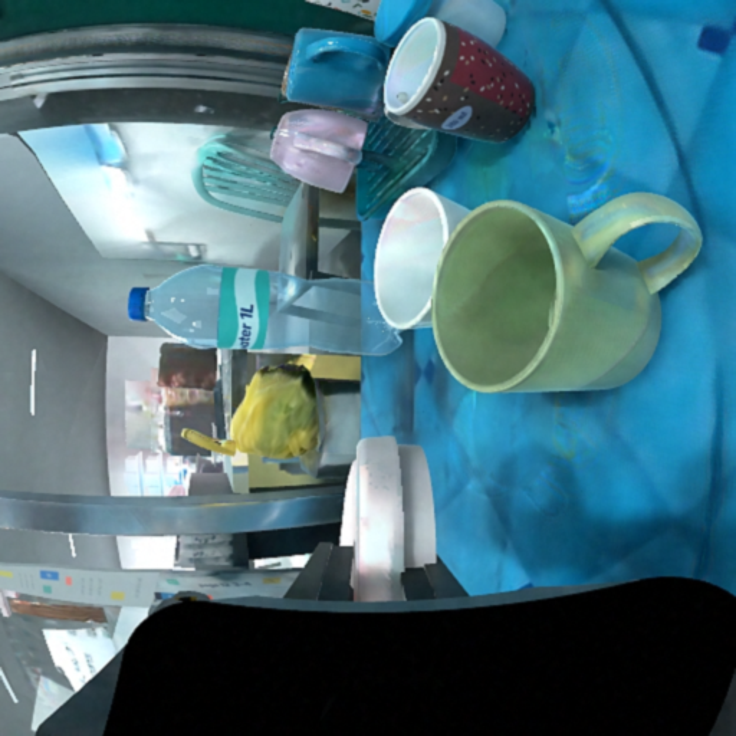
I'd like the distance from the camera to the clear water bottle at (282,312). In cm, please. 32.2 cm
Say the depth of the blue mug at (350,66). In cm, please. 26.1 cm
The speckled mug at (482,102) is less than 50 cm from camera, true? yes
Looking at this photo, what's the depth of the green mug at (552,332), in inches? 4.5 in
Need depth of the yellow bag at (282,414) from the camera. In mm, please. 586 mm
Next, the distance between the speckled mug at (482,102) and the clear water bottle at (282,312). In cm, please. 23.2 cm
